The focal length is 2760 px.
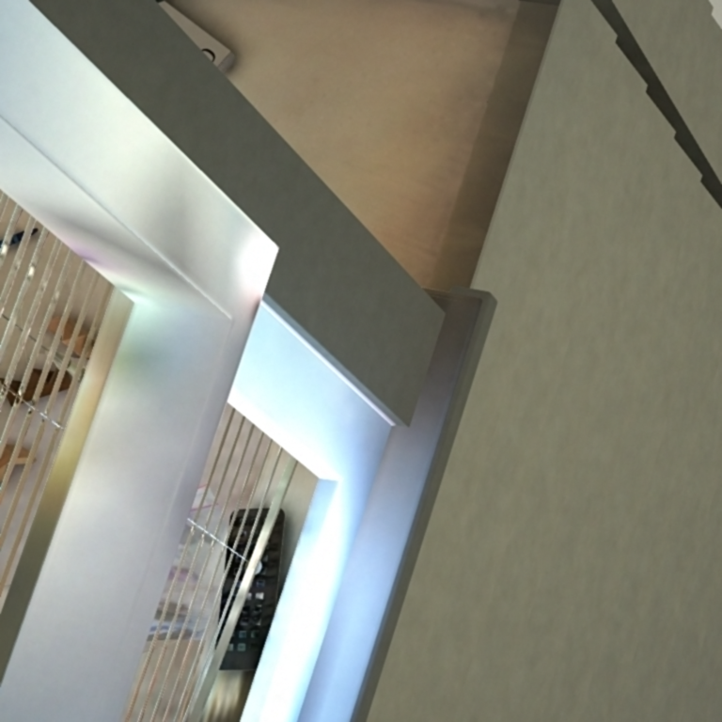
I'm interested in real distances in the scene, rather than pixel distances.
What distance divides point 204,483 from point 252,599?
0.189 m

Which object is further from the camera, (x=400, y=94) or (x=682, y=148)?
(x=682, y=148)

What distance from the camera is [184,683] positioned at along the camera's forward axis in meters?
2.338

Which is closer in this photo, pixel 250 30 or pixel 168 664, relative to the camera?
pixel 168 664

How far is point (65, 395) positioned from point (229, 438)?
0.175 metres

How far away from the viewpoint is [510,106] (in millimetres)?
2428

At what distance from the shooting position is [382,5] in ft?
8.257

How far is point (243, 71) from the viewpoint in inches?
100.23

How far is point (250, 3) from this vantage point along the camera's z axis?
2.572 m

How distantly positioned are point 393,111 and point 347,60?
0.075 meters

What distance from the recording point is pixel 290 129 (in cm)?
250.4

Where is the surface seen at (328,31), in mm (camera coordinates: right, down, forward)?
(-30, -302, 2528)

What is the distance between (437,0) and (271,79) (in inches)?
6.69

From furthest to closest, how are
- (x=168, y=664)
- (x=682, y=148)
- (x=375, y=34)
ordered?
(x=682, y=148) → (x=375, y=34) → (x=168, y=664)

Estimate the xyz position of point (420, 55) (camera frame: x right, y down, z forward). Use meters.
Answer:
(0.054, -0.274, 2.481)

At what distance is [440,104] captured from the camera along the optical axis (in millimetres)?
2455

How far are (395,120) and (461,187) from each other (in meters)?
0.098

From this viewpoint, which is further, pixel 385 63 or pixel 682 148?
pixel 682 148

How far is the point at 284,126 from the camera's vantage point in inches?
98.72

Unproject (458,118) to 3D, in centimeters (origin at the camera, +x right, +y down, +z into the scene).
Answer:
(8.6, -21.4, 244.3)

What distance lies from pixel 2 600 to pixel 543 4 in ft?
2.340

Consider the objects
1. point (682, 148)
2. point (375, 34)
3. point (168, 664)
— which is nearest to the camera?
point (168, 664)

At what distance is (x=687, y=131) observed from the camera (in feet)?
8.628
